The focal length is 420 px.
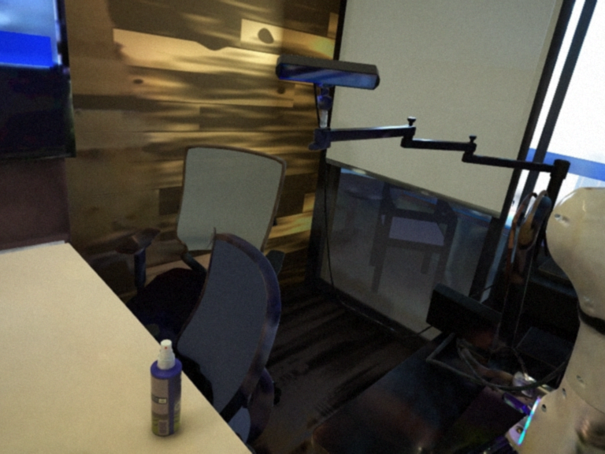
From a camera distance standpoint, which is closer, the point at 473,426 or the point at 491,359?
the point at 473,426

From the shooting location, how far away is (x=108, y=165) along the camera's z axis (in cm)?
176.7

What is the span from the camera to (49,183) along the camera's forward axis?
1.362m

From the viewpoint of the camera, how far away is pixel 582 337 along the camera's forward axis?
0.486m

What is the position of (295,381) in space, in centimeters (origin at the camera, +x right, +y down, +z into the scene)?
(-3.1, 73.8, 201.4)

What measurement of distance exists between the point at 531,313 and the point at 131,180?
1.597m

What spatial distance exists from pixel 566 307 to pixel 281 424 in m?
1.246

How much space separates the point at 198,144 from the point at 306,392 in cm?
121.8

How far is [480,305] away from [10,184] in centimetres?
133.5

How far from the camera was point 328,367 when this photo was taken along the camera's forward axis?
2.133m

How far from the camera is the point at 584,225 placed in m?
0.422

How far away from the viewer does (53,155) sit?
129.2 cm

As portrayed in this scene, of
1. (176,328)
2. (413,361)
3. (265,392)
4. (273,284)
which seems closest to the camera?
(413,361)

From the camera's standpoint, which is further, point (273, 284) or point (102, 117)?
point (102, 117)

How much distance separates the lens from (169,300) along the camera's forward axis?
165.2 centimetres

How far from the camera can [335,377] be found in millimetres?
2066

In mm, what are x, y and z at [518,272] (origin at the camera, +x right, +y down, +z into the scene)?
(386, 81, 731)

